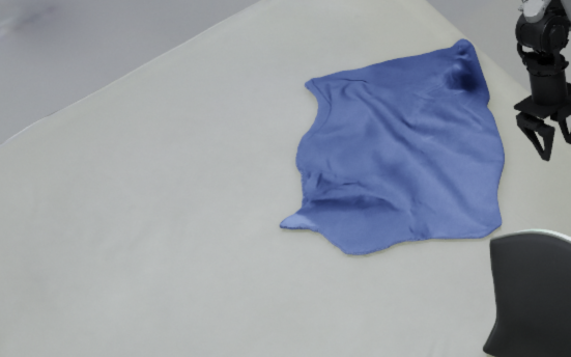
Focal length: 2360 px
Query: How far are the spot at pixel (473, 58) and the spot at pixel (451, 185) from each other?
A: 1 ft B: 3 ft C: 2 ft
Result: A
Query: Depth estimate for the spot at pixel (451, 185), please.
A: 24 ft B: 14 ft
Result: B
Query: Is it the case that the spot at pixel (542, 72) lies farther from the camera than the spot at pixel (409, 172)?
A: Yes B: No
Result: B
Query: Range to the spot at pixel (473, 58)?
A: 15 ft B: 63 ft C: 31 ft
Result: A
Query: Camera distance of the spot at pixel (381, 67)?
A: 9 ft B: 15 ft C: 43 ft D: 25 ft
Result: B
